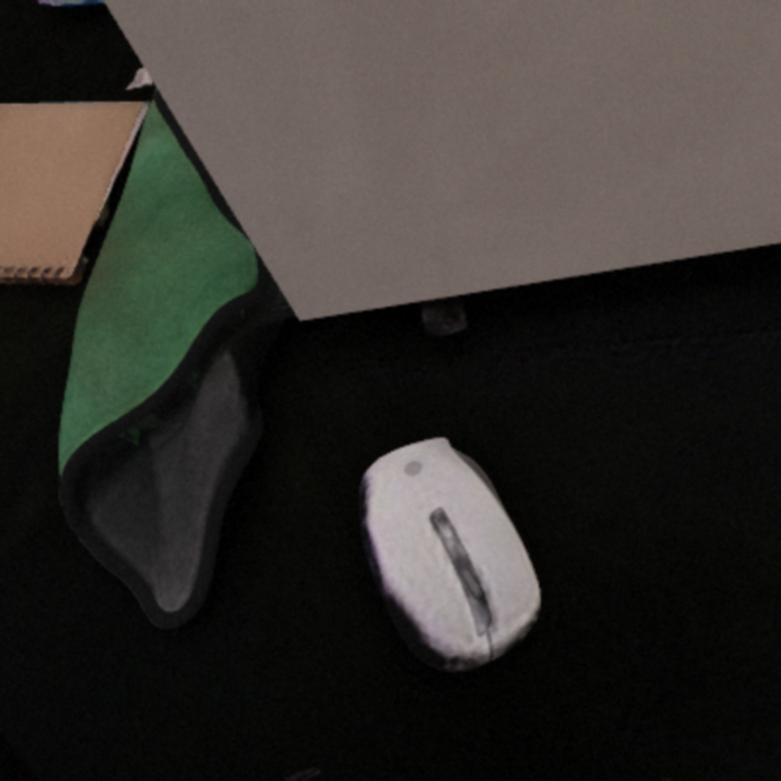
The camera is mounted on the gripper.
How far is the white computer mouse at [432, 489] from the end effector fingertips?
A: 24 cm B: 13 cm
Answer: B
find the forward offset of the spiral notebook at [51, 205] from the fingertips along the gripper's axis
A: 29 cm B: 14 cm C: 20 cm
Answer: A
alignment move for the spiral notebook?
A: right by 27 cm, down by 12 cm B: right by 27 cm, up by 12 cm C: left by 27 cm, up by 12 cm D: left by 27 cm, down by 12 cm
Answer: C
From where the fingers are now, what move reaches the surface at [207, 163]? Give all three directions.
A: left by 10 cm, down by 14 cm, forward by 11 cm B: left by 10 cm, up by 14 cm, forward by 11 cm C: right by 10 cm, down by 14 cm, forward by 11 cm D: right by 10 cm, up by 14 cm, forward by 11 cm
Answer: B
